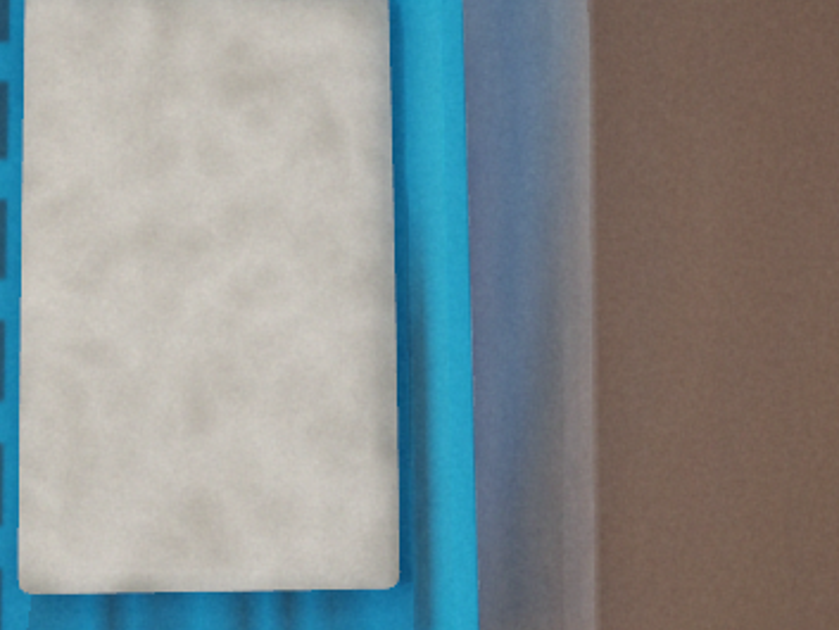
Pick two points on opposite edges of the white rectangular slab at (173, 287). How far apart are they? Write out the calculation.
Actual size ≈ 12.4 cm
Endpoints: (21, 287), (393, 287)
Apparent size = 393 - 21 = 372 px
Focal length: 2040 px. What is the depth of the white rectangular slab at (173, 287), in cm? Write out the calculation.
Depth = focal length × actual size / apparent size = 2040 × 12.4 / 372 = 68.0 cm
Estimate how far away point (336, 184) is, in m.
0.69
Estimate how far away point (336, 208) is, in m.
0.69
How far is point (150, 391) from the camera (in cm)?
67.2
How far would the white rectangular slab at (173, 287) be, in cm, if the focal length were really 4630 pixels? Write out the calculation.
Depth = focal length × actual size / apparent size = 4630 × 12.4 / 372 = 154.3 cm
